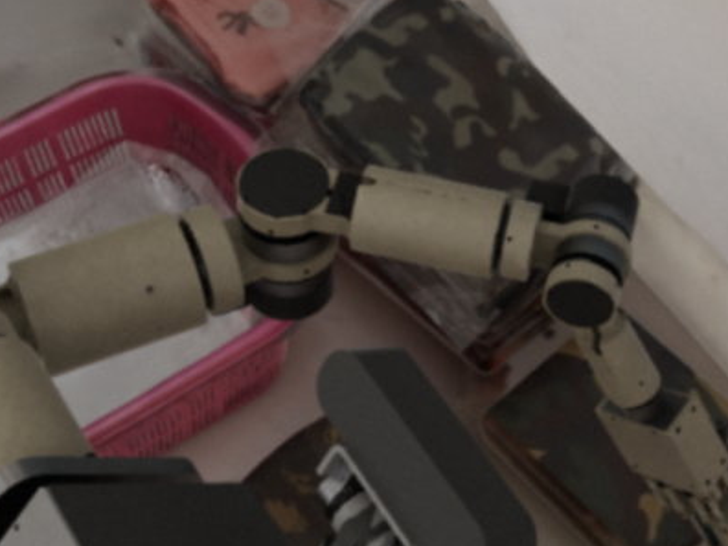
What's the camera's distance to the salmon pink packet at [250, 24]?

approximately 5.8 ft

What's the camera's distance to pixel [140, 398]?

approximately 5.0 ft

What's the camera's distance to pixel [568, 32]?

approximately 3.6 ft

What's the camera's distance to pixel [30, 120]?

approximately 5.6 ft

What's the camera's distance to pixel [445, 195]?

approximately 4.3 ft

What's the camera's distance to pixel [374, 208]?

approximately 4.3 ft

